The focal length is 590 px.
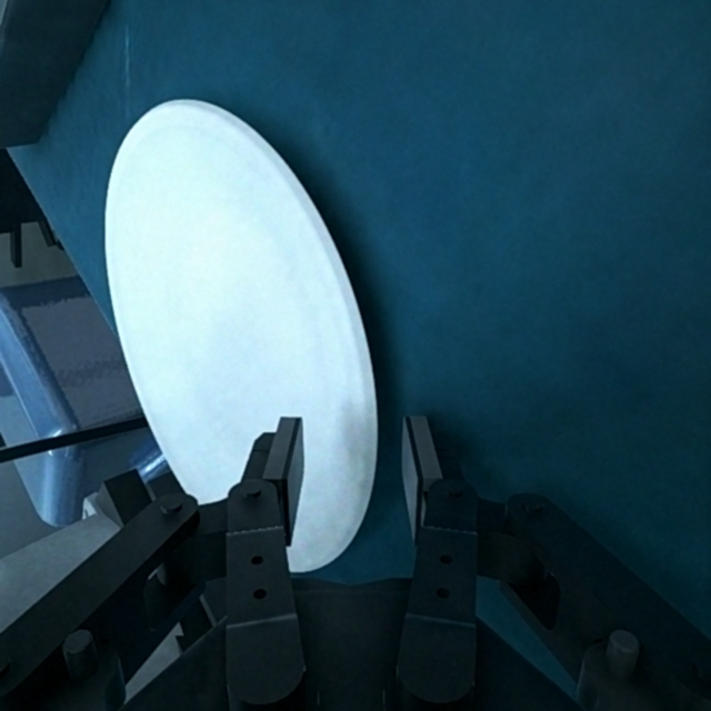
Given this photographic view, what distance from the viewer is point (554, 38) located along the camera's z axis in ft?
0.440

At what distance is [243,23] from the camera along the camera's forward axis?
0.699 feet

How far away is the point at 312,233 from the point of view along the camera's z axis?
0.185 metres

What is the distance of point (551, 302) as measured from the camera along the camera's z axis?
153 millimetres

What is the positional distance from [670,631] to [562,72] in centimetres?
11.9

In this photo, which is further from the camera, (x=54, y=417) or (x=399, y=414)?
(x=54, y=417)

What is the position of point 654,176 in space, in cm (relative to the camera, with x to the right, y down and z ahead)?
(6.4, -3.9, 12.7)

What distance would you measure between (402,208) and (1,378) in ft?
1.795

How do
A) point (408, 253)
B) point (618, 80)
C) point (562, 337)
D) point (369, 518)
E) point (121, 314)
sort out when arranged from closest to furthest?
1. point (618, 80)
2. point (562, 337)
3. point (408, 253)
4. point (369, 518)
5. point (121, 314)

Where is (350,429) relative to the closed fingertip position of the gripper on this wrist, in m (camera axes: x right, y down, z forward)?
(-0.001, -0.005, 0.015)

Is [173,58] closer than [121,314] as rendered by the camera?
Yes

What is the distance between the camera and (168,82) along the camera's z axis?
0.262 m

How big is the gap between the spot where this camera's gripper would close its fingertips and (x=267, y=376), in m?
0.091

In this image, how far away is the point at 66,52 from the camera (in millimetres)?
309

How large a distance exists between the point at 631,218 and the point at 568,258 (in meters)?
0.018

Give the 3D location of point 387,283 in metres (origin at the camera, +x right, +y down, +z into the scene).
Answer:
(0.010, -0.024, 0.195)

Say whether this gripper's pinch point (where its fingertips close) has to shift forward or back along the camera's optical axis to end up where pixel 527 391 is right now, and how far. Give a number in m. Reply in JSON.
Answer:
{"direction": "back", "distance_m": 0.020}

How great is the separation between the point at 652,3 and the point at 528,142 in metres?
0.037

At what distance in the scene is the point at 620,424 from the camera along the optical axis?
5.82 inches

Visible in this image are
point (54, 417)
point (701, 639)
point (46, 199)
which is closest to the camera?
point (701, 639)

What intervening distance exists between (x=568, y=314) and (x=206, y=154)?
0.152 m

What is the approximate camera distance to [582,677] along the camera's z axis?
11.0 centimetres

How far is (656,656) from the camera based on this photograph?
102 millimetres

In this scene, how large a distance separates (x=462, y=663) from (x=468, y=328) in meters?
0.102

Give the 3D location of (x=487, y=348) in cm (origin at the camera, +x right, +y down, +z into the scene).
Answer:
(3.8, -0.2, 17.2)

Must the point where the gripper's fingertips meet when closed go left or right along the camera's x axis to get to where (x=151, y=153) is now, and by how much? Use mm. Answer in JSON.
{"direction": "left", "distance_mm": 87}

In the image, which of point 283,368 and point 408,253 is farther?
point 283,368
